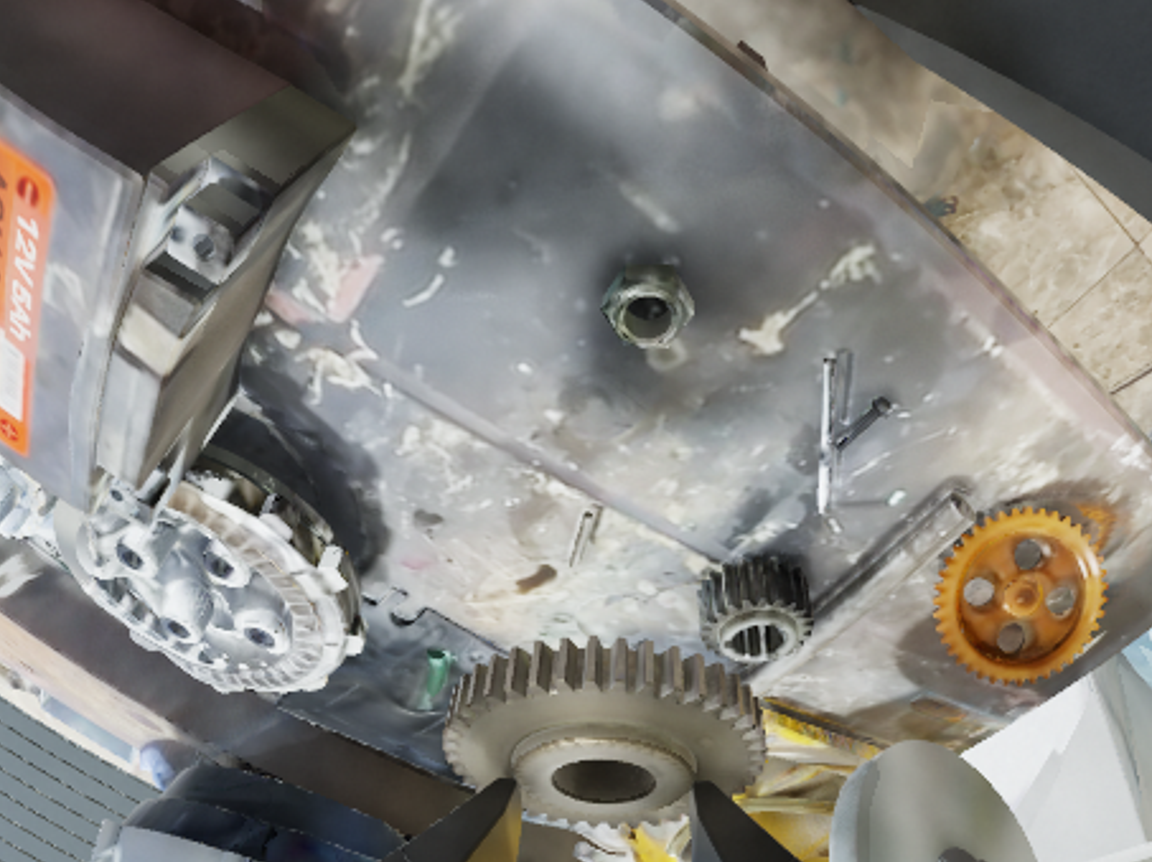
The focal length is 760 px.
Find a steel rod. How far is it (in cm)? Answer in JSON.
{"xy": [855, 596], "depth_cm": 23.9}
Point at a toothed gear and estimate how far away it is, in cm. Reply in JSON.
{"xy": [637, 743], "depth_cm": 11.4}
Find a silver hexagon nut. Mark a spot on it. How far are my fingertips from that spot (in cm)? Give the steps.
Where the fingertips would meet: pixel (615, 794), depth ≈ 12.5 cm
Silver hexagon nut: pixel (614, 303), depth ≈ 18.5 cm
Ahead = object depth - fingertip depth = 18.5 - 12.5 = 6.0 cm
Right of the fingertips ≈ -0.2 cm
Down from the fingertips ≈ -9.4 cm
Straight-line distance = √(ahead² + right² + down²) = √(6.0² + (-0.2)² + (-9.4)²) = 11.2 cm
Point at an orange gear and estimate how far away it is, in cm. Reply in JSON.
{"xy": [985, 542], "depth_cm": 22.6}
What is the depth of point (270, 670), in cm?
23.5
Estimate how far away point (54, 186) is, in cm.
10.8
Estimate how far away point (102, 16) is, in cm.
13.5
